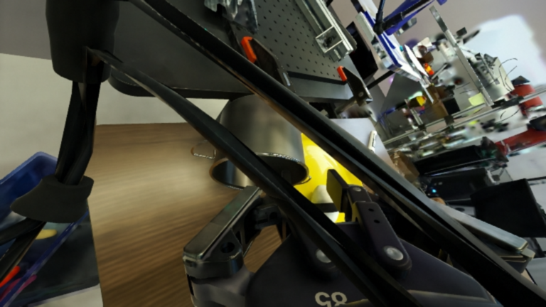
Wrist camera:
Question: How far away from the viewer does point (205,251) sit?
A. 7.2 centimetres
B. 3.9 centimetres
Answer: A

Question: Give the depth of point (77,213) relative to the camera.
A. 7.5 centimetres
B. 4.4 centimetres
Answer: A

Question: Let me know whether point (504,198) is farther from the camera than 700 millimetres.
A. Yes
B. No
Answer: A

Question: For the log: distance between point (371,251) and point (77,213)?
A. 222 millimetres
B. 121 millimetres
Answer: B

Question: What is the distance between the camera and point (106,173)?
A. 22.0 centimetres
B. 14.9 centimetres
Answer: B

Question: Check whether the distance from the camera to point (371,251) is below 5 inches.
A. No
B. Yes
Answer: B

